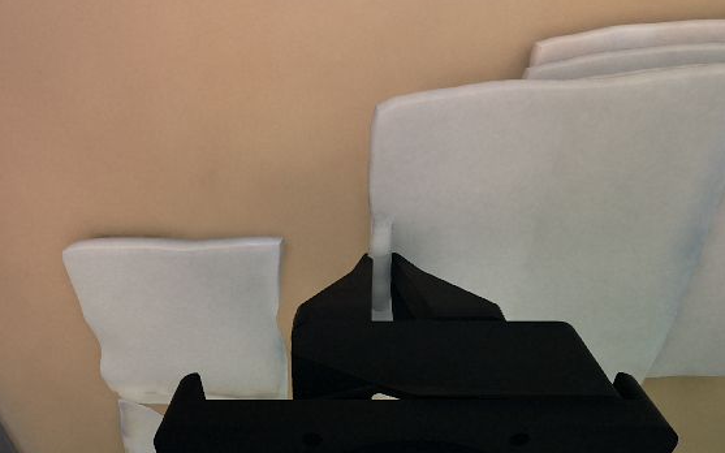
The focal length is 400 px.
Query: Tell me which of the spot at (491, 340) and the spot at (607, 169) is more distant from the lens. Format: JSON
Result: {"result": "spot at (607, 169)"}
Query: From the camera, how far is the spot at (510, 167) (inches)? Format: JSON
Result: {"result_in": 6.6}
Query: whether the spot at (562, 147) is farther from the viewer than the folded towel at (163, 324)
Format: JSON
Result: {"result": false}
Query: If I'm looking through this camera, how far away is the spot at (434, 145) (inches)? Format: JSON
Result: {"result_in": 6.1}
Query: I want the one farther from the camera, the spot at (178, 237) or the spot at (582, 195). Format: JSON
Result: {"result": "spot at (178, 237)"}
Query: Any idea how far the folded towel at (163, 324) is from the spot at (178, 237) (inches)? Format: JSON
Result: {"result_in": 2.9}
Query: Q: distance between the spot at (434, 145) and the spot at (582, 195) (inches)? Format: JSON
Result: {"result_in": 2.9}
